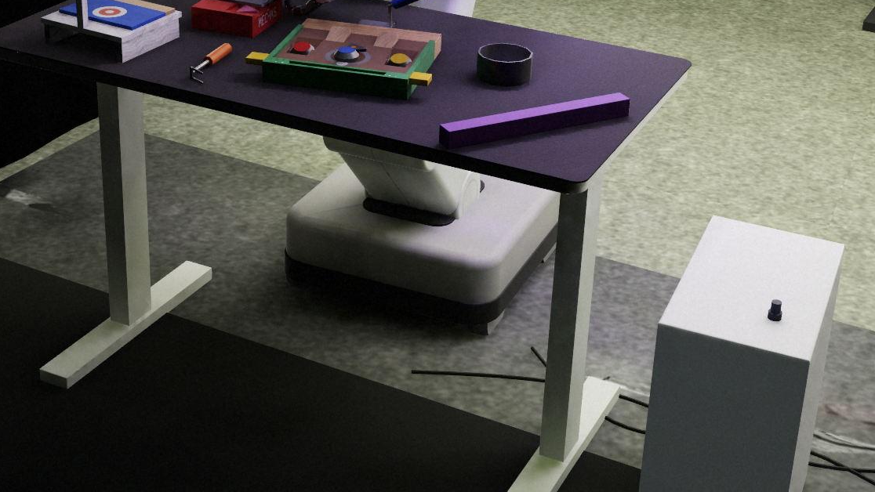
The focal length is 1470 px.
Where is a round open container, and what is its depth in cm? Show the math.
Position in the image: (511, 73)
Opposite edges: (476, 62), (531, 66)
Apparent size = sqrt((531 - 476)^2 + (66 - 62)^2) = 55 px
Actual size ≈ 9.7 cm
Distance = focal length * actual size / apparent size = 1470 * 9.7 / 55 = 259.3 cm
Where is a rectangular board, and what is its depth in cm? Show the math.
Position in the image: (288, 73)
Opposite edges: (274, 49), (428, 67)
Apparent size = sqrt((428 - 274)^2 + (67 - 49)^2) = 155 px
Actual size ≈ 27.6 cm
Distance = focal length * actual size / apparent size = 1470 * 27.6 / 155 = 261.8 cm
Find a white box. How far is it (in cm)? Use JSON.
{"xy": [729, 449], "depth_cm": 235.4}
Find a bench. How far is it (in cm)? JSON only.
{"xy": [137, 37], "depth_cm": 264.4}
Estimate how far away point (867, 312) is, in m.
3.396
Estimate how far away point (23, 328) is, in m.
3.178
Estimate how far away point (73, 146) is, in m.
4.054
